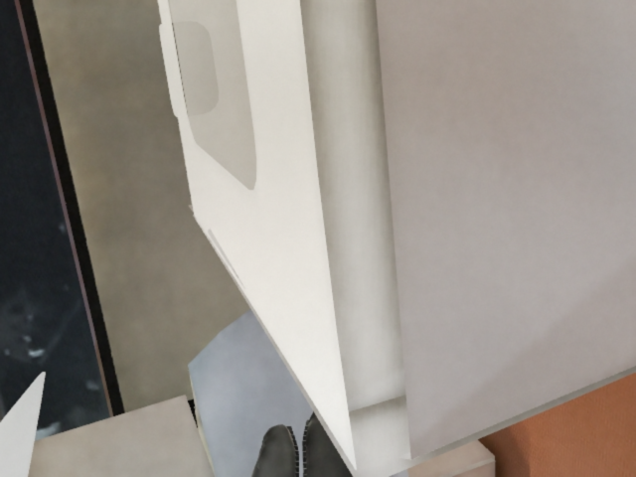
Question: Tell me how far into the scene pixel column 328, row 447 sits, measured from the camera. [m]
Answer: 0.09 m or so.

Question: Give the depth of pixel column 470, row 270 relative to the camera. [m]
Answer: It's 0.06 m away.

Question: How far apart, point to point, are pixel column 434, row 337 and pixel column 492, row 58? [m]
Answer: Roughly 0.03 m.

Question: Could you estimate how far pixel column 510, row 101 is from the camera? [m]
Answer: It's 0.06 m away.

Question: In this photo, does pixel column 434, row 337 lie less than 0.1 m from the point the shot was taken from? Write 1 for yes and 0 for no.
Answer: 1

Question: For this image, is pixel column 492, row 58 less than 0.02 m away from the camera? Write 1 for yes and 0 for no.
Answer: 0

